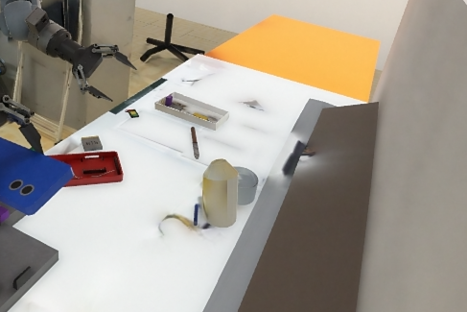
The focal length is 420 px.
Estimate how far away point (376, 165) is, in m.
0.697
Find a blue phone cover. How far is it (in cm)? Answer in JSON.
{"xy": [25, 190], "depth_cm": 55.6}
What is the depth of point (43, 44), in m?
0.945
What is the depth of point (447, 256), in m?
0.250
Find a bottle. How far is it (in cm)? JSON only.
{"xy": [221, 185], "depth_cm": 71.6}
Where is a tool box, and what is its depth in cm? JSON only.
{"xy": [214, 112], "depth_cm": 110.8}
